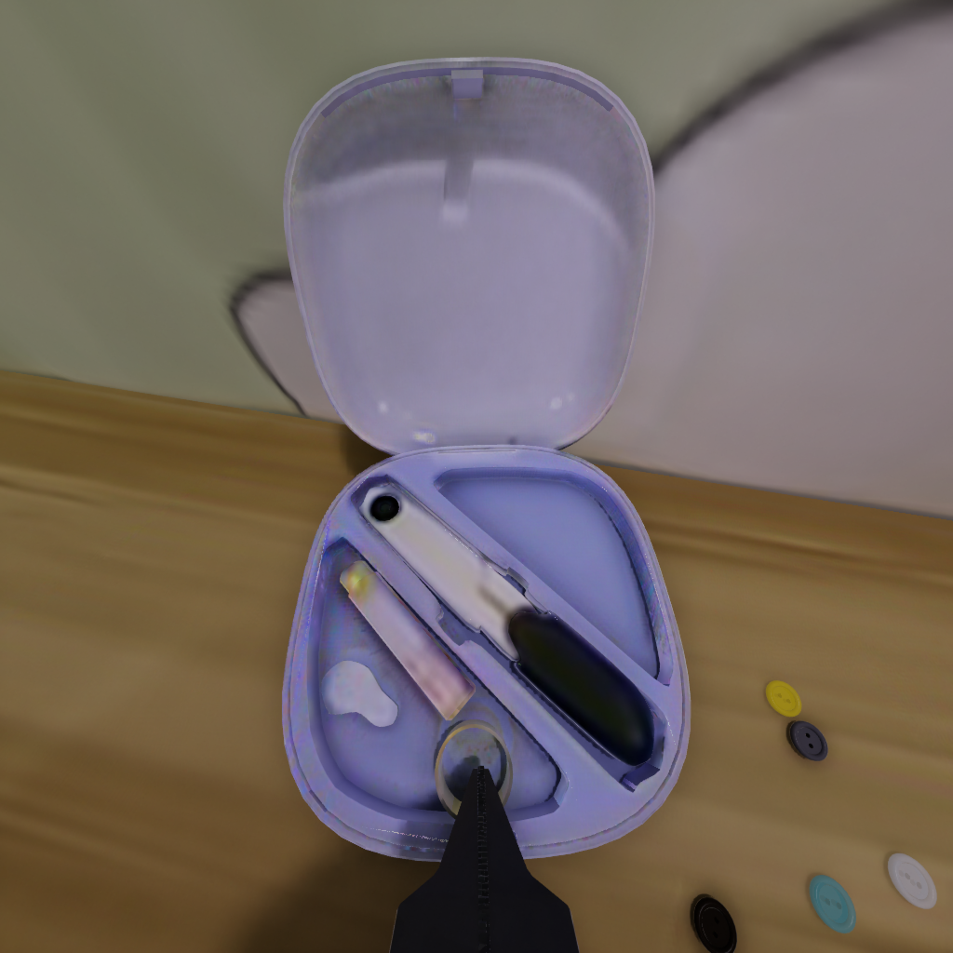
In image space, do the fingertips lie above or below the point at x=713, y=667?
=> Below.
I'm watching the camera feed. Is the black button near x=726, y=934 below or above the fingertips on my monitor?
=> Below.
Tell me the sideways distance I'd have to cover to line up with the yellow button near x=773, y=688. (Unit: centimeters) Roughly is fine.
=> Right: 11 centimeters.
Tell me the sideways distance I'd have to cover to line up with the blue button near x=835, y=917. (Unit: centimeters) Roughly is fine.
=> Right: 10 centimeters.
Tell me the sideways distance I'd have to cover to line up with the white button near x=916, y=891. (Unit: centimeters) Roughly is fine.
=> Right: 13 centimeters.
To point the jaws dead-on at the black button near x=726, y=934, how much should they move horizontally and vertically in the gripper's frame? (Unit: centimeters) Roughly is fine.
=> Right: 7 centimeters; down: 6 centimeters.
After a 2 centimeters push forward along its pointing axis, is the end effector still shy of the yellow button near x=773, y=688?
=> Yes.
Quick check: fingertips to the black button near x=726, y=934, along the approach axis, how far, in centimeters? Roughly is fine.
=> 1 centimeter.
